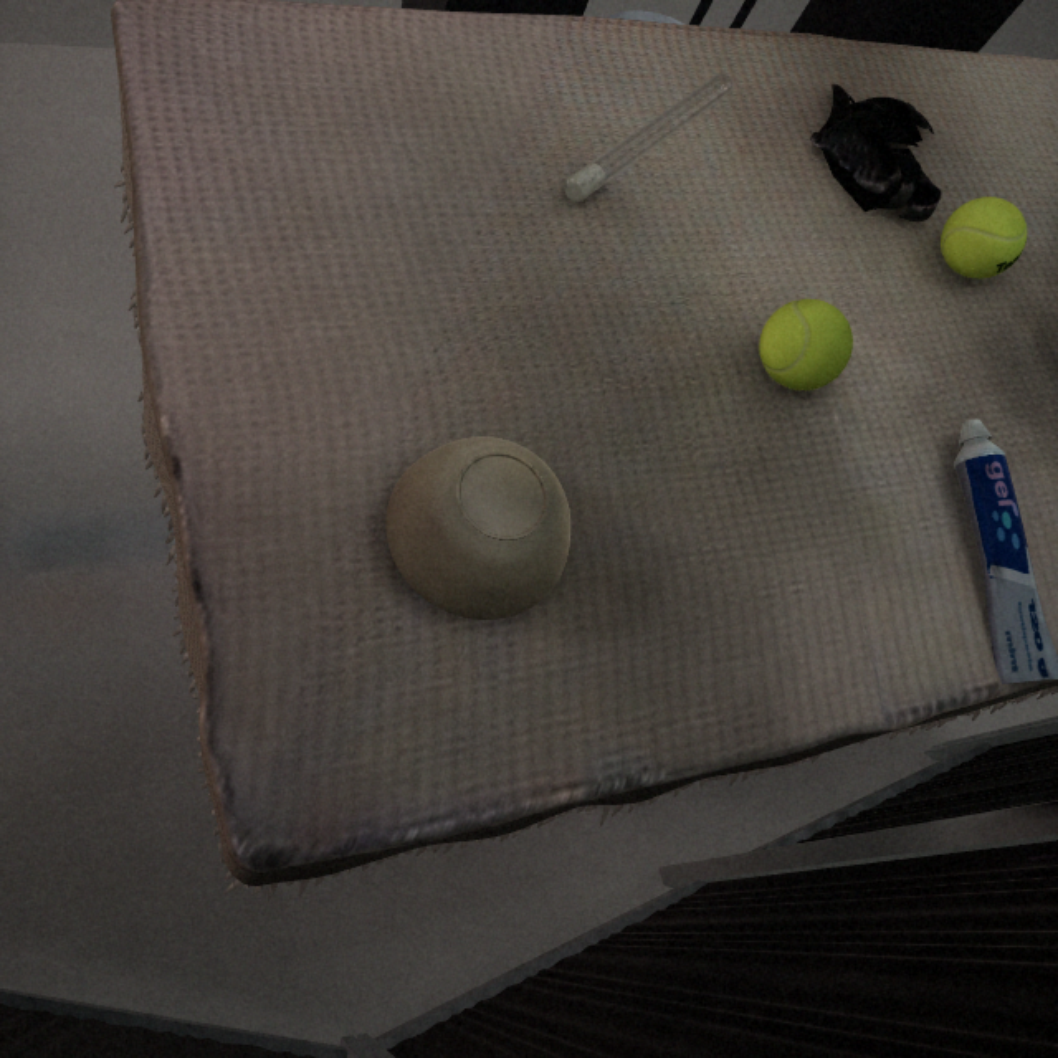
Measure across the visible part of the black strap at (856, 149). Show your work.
Actual size ≈ 9.4 cm
Edge pixels: (810, 138), (920, 164)
Apparent size = √((920 − 810)² + (164 − 138)²) = 113 px
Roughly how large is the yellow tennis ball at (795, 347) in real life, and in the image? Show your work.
Actual size ≈ 6.4 cm
Edge pixels: (762, 360), (850, 327)
Apparent size = √((850 − 762)² + (360 − 327)²) = 94 px
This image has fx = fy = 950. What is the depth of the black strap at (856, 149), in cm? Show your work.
Depth = focal length × actual size ÷ apparent size = 950 × 9.4 ÷ 113 = 79.0 cm
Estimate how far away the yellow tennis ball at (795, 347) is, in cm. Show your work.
Depth = focal length × actual size ÷ apparent size = 950 × 6.4 ÷ 94 = 64.7 cm
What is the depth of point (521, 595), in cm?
57.1
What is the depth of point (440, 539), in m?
0.546
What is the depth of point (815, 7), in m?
1.165
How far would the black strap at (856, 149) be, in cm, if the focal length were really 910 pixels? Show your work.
Depth = focal length × actual size ÷ apparent size = 910 × 9.4 ÷ 113 = 75.7 cm
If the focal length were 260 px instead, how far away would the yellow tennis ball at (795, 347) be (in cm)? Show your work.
Depth = focal length × actual size ÷ apparent size = 260 × 6.4 ÷ 94 = 17.7 cm
